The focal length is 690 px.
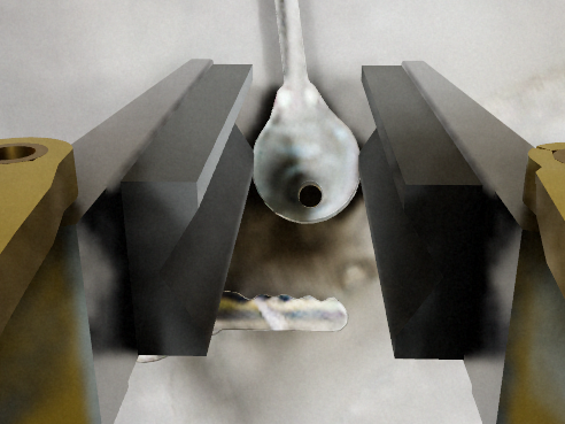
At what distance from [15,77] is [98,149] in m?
0.091

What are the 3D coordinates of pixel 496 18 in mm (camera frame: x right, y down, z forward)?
(47, -43, 151)

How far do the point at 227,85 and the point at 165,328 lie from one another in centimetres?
5.0

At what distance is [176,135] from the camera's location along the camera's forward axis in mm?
84

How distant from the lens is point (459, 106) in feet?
0.308

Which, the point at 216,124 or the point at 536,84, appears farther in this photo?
the point at 536,84

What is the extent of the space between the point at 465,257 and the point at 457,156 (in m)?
0.012

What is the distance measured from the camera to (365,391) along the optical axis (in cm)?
14.5

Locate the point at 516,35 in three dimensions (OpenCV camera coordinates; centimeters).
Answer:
(5.1, -3.9, 15.1)

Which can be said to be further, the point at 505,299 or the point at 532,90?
the point at 532,90

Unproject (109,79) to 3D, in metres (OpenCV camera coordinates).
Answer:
(-0.038, -0.029, 0.153)

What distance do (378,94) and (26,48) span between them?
0.089m

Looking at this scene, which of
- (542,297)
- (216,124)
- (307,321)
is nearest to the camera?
(542,297)

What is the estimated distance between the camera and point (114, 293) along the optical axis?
0.066 m

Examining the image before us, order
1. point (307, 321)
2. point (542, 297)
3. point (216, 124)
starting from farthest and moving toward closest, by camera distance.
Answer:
1. point (307, 321)
2. point (216, 124)
3. point (542, 297)

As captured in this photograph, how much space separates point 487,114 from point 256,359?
3.11 inches

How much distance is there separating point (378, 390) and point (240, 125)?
2.52 inches

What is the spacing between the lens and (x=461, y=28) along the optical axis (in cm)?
15.1

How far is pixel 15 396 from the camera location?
0.199ft

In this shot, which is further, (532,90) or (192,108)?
(532,90)

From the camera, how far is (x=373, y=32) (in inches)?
5.98

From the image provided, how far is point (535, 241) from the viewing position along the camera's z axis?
0.054 metres

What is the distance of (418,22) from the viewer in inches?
5.97
